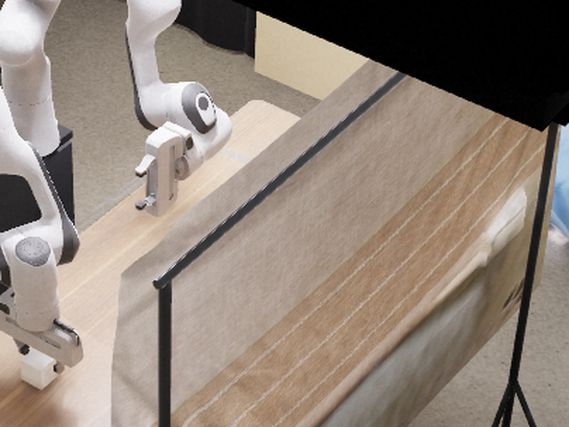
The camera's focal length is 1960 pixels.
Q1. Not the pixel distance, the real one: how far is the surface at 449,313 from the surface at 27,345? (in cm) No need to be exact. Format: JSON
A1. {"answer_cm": 96}

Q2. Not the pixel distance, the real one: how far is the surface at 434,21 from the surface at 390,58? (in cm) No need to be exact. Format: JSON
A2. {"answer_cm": 6}

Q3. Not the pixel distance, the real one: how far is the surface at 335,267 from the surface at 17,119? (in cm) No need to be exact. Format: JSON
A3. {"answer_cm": 108}

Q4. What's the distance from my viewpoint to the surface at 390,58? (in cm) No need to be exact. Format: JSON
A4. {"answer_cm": 216}

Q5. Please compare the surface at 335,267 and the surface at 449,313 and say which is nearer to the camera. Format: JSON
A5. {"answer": "surface at 335,267"}

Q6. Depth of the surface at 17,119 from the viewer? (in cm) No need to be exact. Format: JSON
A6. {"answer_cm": 445}

